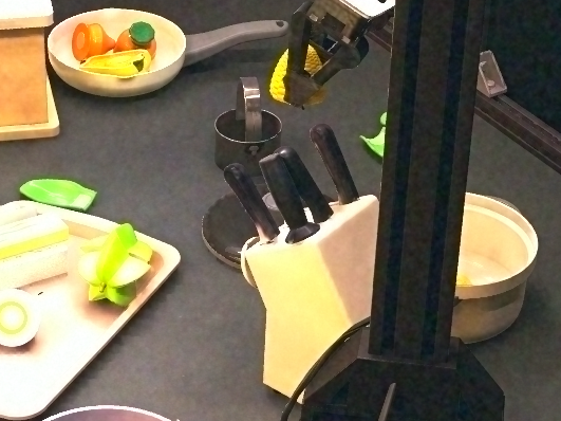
Where along the depth axis is the white egg at (15, 323), counting from the camera? Roughly is fine. Answer: ~1.2 m
Measure the straight-line distance from the black-handled utensil at (273, 166) to the white egg at (15, 323). Roughly is fine. Answer: ~0.2 m
Say whether pixel (481, 344) is located less than 1 m from the camera that shot this. Answer: No
Does the gap between the lens and the frying pan at (174, 55) exceed 3 m? Answer: No
The black-handled utensil at (273, 166) — depth? Roughly is fine. Answer: ~1.1 m
